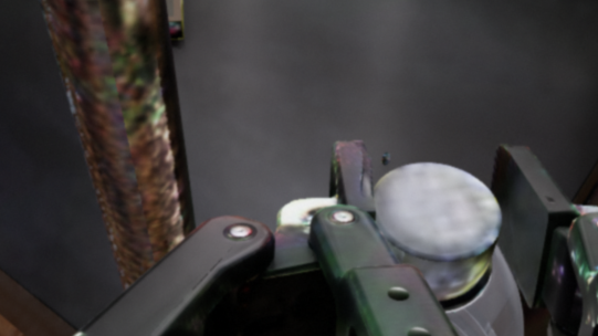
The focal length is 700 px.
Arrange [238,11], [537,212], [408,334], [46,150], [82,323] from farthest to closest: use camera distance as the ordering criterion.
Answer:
1. [238,11]
2. [46,150]
3. [82,323]
4. [537,212]
5. [408,334]

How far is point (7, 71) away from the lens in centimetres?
55.2

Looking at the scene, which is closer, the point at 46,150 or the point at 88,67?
the point at 88,67

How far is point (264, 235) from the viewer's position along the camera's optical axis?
0.392ft

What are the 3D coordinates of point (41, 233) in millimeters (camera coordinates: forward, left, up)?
(447, 166, -42)

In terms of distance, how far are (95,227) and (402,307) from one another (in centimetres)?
38.6

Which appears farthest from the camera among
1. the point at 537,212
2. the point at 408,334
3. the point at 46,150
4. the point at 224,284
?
the point at 46,150

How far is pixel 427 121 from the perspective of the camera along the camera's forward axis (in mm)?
524

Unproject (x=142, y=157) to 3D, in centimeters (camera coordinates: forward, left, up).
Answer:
(16.2, 3.7, 0.2)

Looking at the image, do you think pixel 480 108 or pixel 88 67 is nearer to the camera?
pixel 88 67

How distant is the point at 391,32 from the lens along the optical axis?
595mm

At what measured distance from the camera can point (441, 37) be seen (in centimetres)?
59.2

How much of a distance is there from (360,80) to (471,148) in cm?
10.5

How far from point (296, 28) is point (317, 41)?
0.082ft

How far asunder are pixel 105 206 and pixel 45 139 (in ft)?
1.16

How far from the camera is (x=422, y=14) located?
61.3 centimetres

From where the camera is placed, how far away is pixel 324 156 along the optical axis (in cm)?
49.8

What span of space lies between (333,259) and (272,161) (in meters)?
0.38

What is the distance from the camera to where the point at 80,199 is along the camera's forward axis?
1.531ft

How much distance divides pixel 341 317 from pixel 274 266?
1.8cm

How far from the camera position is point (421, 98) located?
0.54 meters

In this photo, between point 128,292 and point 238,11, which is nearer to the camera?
point 128,292

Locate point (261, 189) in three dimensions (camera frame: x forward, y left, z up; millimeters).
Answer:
(476, 26, -15)
